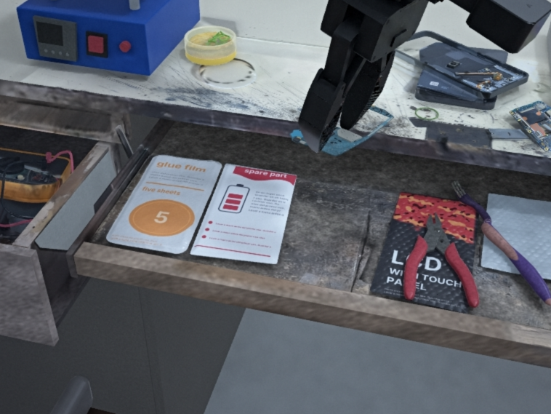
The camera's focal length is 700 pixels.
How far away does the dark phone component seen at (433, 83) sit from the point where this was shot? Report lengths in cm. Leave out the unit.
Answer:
83.9
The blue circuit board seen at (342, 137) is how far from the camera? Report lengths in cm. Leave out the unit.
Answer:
70.2
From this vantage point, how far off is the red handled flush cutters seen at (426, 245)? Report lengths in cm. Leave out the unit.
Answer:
73.7
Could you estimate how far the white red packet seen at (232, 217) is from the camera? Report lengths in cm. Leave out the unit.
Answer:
77.2
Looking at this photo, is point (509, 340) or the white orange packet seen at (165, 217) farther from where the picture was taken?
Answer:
white orange packet seen at (165, 217)
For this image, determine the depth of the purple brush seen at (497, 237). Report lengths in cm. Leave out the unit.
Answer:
73.8
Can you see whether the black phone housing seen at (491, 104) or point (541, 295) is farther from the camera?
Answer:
black phone housing seen at (491, 104)
